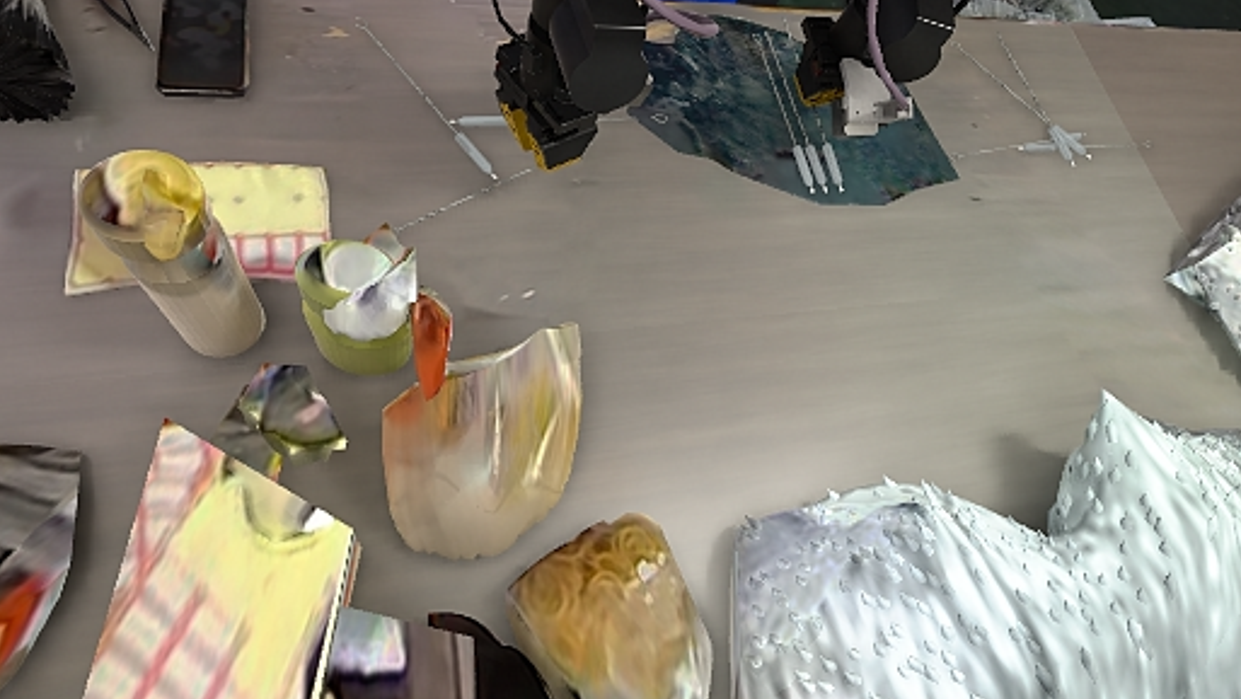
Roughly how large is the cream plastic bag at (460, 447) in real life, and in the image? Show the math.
Actual size ≈ 16.0 cm
Opposite edges: (382, 458), (578, 432)
Size in pixels = √((578 - 382)² + (458 - 432)²) = 198 px
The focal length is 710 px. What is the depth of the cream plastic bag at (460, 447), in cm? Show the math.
Distance from the camera = focal length · actual size / size in pixels = 710 · 16.0 / 198 = 57.4 cm
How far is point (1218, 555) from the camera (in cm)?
57.4
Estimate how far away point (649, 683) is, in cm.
53.7
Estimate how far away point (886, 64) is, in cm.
64.8
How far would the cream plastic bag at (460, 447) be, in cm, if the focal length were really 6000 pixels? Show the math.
Distance from the camera = focal length · actual size / size in pixels = 6000 · 16.0 / 198 = 484.8 cm
